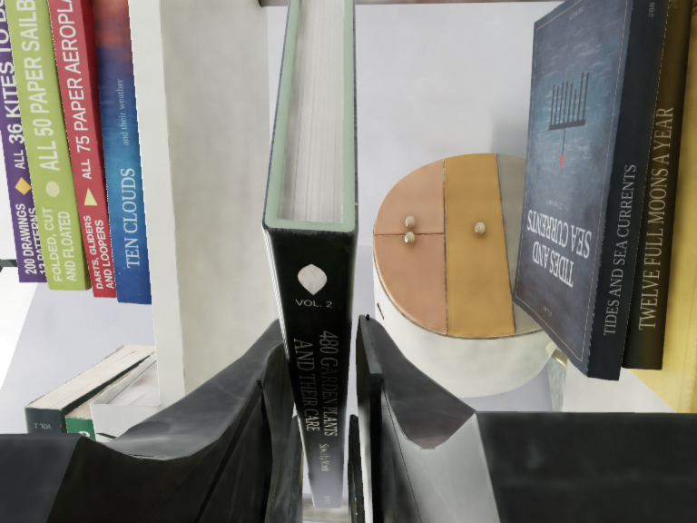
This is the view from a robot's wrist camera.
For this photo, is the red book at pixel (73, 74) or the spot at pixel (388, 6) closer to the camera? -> The red book at pixel (73, 74), I think.
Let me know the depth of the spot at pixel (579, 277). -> Close to 28.7 centimeters.
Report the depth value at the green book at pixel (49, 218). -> The depth is 27.9 centimeters.
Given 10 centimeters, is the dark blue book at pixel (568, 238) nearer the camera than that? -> No.
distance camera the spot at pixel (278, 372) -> Maybe 11.6 centimeters.
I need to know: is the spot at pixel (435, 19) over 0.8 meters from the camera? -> No.
